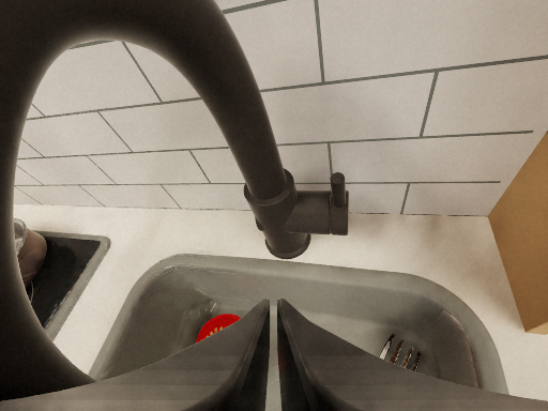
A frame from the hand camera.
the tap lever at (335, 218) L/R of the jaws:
right
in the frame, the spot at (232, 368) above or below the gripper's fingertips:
below
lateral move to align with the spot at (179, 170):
left 8 cm
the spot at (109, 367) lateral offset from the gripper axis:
left 11 cm
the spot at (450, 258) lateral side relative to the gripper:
right
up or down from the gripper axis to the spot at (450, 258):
down
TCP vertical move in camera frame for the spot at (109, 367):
down
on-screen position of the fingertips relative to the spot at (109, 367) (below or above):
above
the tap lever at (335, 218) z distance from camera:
16 cm
